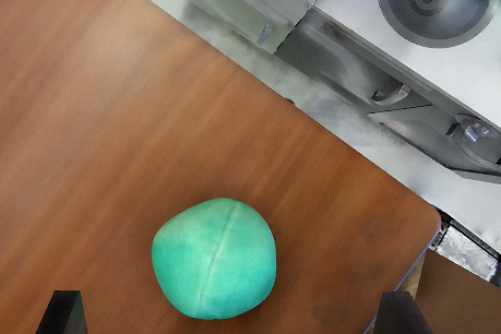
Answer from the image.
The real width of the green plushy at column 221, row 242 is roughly 5.8 centimetres.
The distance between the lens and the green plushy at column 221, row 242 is 17.8 centimetres.
